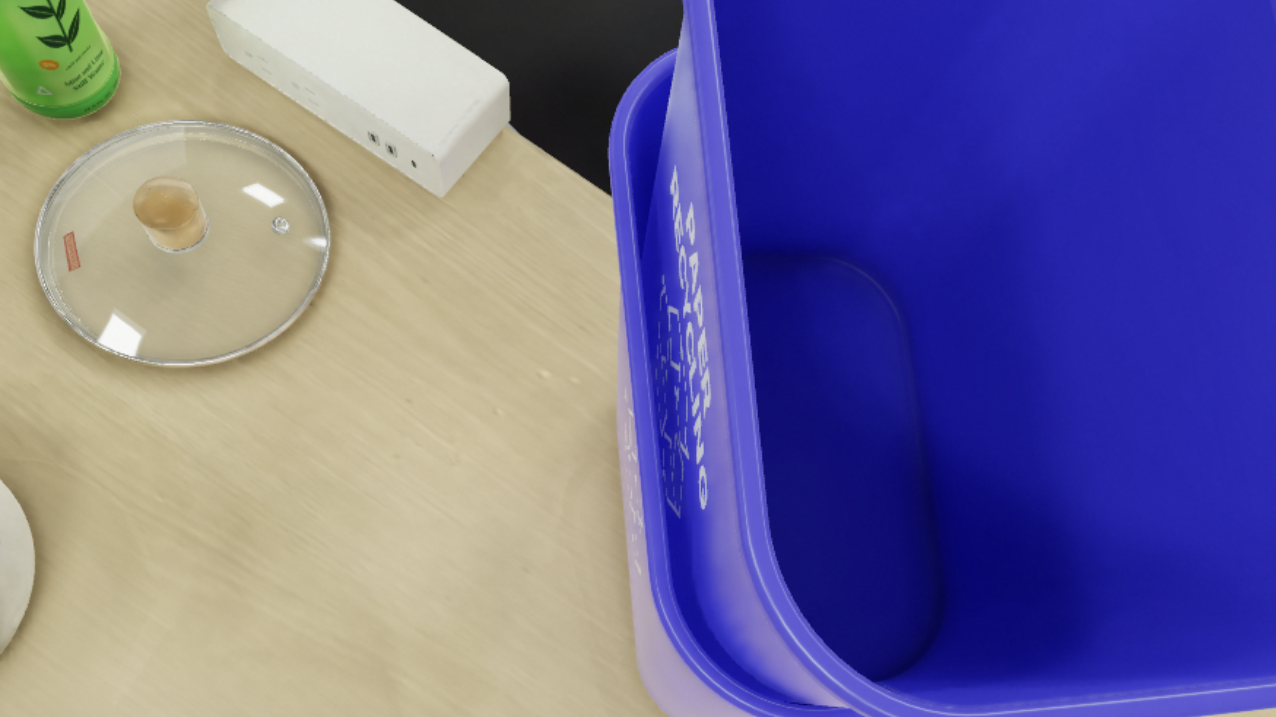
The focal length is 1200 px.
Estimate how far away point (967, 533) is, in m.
0.601
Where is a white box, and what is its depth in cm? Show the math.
Position in the image: (397, 56)
Opposite edges: (320, 118), (397, 3)
Size in the image = sqrt((397 - 320)**2 + (118 - 3)**2) = 138 px
Actual size ~ 9.0 cm
Distance from the camera = focal length * actual size / size in the image = 1200 * 9.0 / 138 = 78.3 cm
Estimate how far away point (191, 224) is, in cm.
69.9
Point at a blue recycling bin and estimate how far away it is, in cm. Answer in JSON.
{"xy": [683, 691], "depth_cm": 53.4}
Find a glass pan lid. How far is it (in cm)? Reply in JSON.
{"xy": [111, 260], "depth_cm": 71.3}
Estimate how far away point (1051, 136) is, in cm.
50.8
